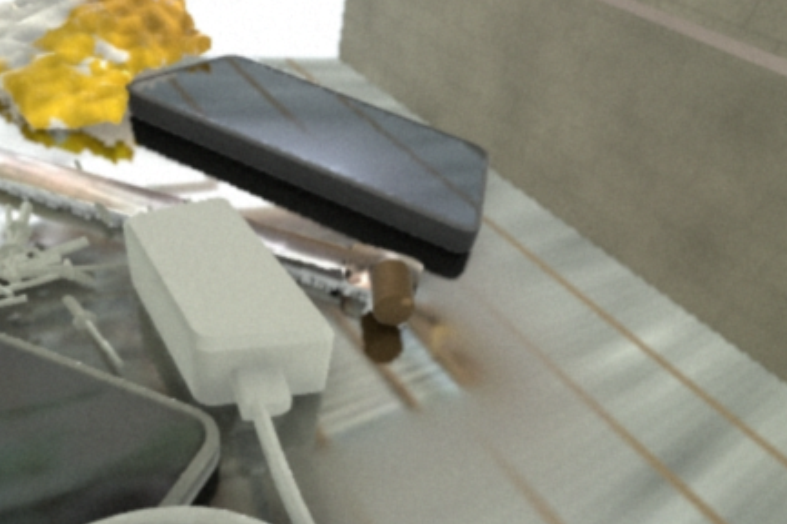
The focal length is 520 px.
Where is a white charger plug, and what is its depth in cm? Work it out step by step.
Pixel: (209, 306)
Opposite edges: (163, 340), (283, 269)
Apparent size = sqrt((283 - 163)**2 + (340 - 269)**2) = 139 px
Real size ~ 3.7 cm
Distance = focal length * real size / apparent size = 520 * 3.7 / 139 = 13.8 cm
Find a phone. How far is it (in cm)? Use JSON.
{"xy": [400, 186], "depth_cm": 22.0}
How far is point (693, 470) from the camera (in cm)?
15.5
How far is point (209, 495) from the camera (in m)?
0.12
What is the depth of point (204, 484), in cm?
12.2
